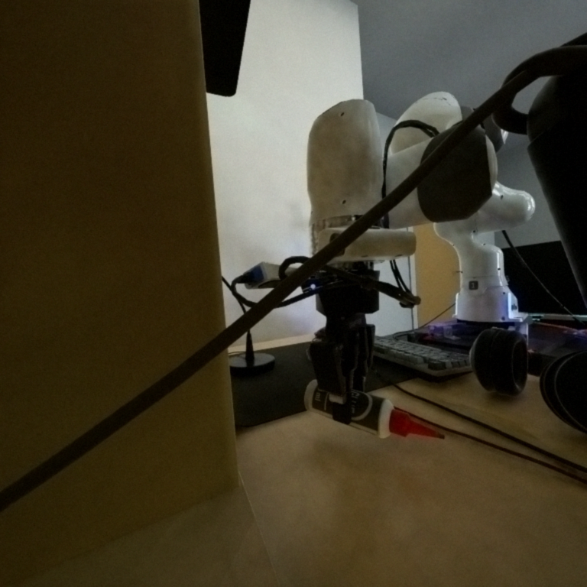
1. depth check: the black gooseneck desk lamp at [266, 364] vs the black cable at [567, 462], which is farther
The black gooseneck desk lamp
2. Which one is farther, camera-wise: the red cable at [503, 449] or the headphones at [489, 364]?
The headphones
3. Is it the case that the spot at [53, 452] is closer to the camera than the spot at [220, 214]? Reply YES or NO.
YES
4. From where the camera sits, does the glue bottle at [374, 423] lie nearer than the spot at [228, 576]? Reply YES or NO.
NO
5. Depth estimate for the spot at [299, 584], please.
About 5.9 inches
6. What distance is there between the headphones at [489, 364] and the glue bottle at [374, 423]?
About 8.9 inches
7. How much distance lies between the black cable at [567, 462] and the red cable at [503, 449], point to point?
About 1.9 inches
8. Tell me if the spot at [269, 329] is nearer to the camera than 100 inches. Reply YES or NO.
YES
